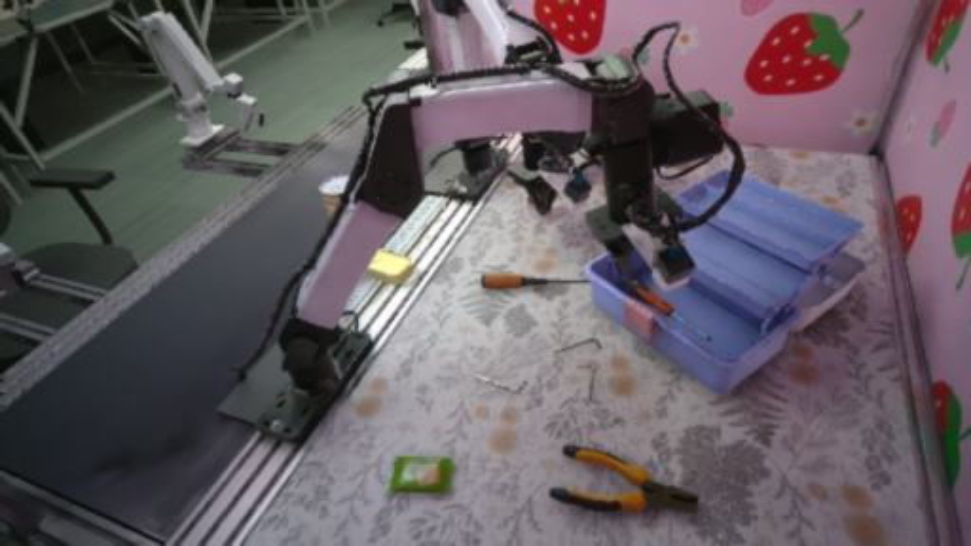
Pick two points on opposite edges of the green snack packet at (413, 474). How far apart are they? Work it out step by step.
True span ≈ 7.6 cm
Opposite edges: (390, 473), (450, 476)
Span in pixels = √((450 − 390)² + (476 − 473)²) = 60 px
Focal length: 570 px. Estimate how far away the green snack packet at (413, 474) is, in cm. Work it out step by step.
Depth = focal length × true span / span in pixels = 570 × 7.6 / 60 = 72.2 cm
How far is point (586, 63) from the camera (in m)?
0.59
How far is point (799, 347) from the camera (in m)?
0.80
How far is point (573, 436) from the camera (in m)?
0.73
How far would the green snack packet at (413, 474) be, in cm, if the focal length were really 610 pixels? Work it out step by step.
Depth = focal length × true span / span in pixels = 610 × 7.6 / 60 = 77.3 cm
